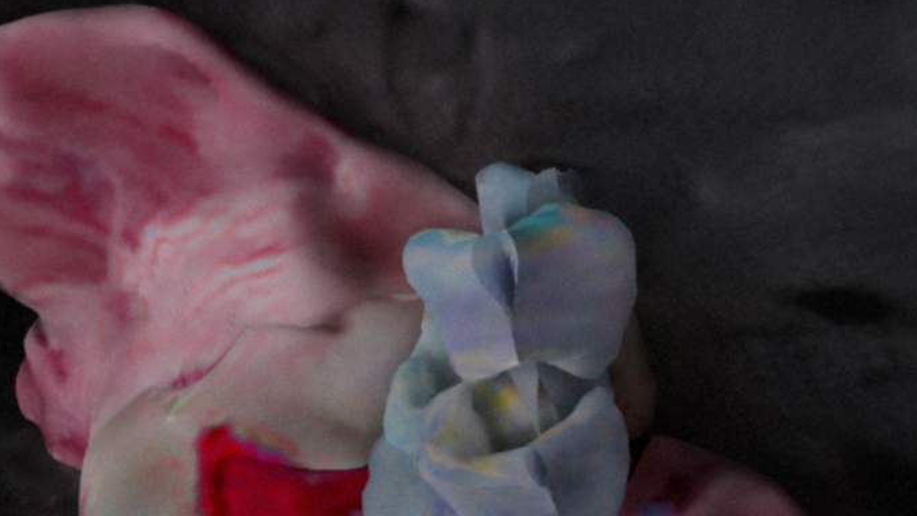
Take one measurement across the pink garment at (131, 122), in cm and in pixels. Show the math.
Physical span ~ 7.5 cm
Edges: (71, 8), (242, 333)
Apparent span = sqrt((242 - 71)**2 + (333 - 8)**2) = 367 px
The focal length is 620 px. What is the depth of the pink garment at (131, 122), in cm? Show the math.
Distance from the camera = focal length * physical span / apparent span = 620 * 7.5 / 367 = 12.7 cm
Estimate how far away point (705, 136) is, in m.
0.090
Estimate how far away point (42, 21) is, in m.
0.125
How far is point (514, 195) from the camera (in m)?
0.099
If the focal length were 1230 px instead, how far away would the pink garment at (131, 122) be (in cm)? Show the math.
Distance from the camera = focal length * physical span / apparent span = 1230 * 7.5 / 367 = 25.1 cm
